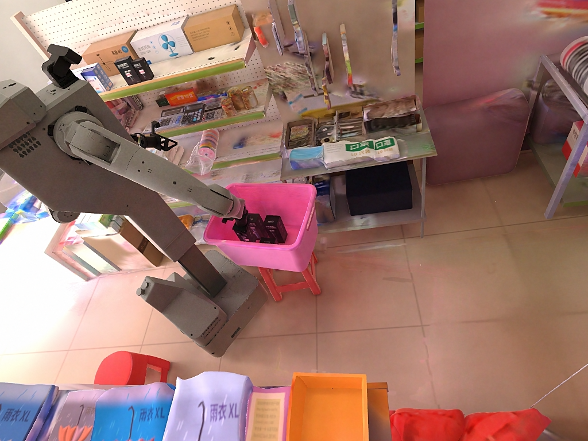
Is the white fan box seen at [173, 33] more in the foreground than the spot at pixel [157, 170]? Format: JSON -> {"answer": false}
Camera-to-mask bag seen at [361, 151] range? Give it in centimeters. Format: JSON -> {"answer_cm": 176}
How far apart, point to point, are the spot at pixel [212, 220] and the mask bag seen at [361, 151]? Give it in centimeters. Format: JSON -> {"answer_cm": 85}
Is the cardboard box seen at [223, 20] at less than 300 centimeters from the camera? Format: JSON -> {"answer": true}
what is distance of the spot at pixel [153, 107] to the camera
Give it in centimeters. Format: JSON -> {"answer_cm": 217}
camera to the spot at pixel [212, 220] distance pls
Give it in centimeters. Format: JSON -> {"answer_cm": 181}
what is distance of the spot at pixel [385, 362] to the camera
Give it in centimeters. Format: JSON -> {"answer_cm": 187}
